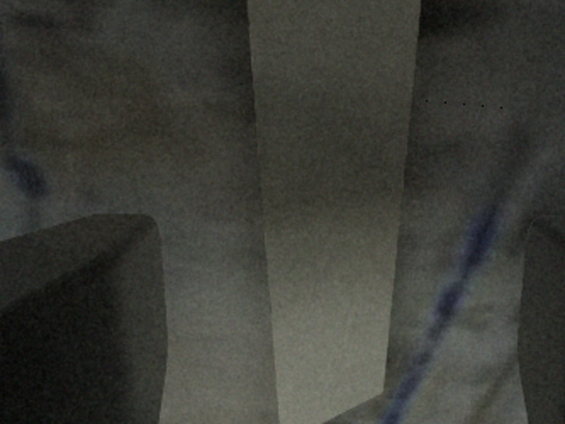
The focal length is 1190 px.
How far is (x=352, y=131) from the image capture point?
73 millimetres

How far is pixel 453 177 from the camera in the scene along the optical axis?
8.1 centimetres

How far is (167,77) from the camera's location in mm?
73

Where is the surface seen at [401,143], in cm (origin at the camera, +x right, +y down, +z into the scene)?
(0.7, -0.4, 7.4)

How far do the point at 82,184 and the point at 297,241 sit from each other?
0.015 metres

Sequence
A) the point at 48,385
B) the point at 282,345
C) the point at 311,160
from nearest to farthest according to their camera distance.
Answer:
the point at 48,385 < the point at 311,160 < the point at 282,345

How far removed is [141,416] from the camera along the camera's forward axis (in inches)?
2.59

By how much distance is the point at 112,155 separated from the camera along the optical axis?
0.079 m

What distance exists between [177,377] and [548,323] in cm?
4.7

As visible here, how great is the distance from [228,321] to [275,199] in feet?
0.067

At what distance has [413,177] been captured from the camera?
0.264 ft

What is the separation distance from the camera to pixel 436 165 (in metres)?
0.080

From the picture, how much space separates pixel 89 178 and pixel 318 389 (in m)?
0.032

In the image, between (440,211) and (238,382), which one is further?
(238,382)

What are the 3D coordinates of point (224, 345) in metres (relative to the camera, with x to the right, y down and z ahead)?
(-0.005, 0.011, 0.100)

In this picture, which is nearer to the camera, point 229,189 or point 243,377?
point 229,189

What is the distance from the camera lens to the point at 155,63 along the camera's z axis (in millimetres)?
72
